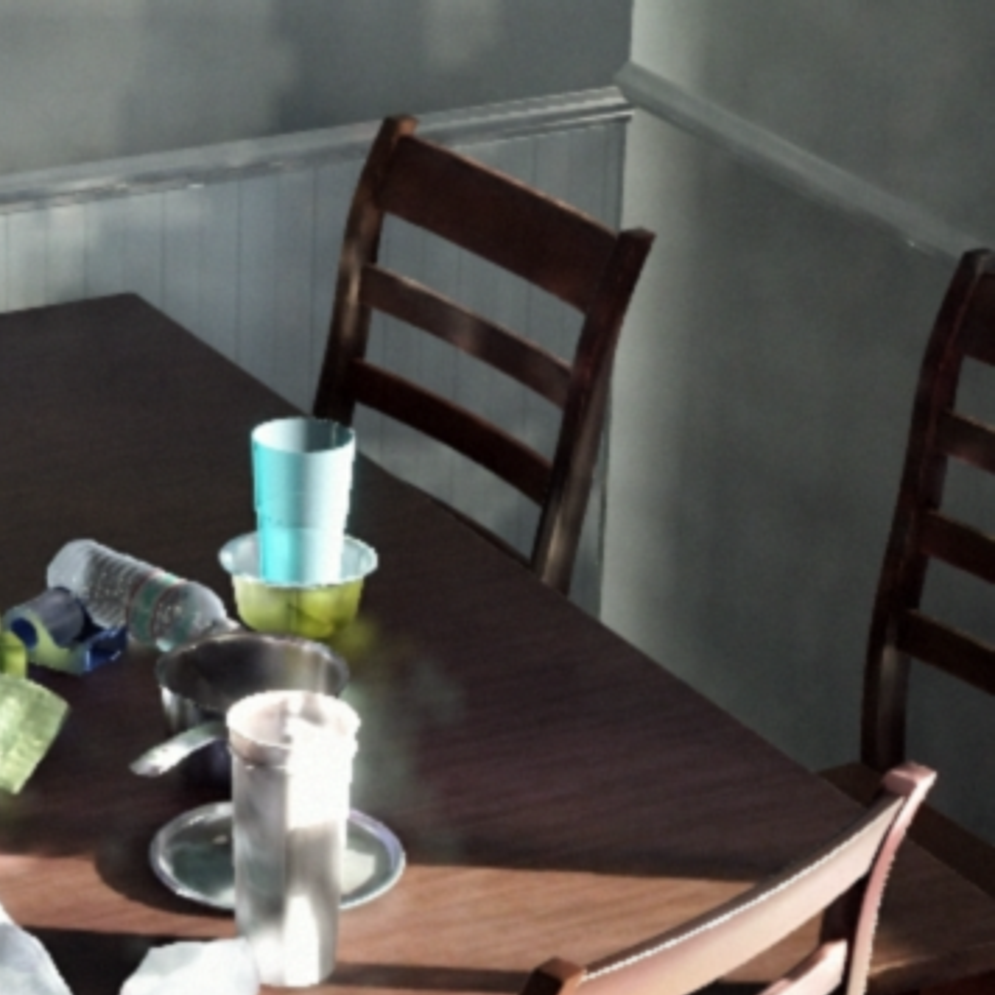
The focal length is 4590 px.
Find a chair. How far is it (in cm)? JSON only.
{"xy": [658, 962], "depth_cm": 301.4}
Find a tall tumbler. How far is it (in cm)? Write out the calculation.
Pixel: (300, 920)
Opposite edges: (292, 691), (292, 986)
Size in pixels = 986 - 691 = 295 px
Actual size ≈ 21.3 cm
Depth = focal length · actual size / size in pixels = 4590 · 21.3 / 295 = 331.4 cm
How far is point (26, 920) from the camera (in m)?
3.41
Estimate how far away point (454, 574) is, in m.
4.00
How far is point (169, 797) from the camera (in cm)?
360.1
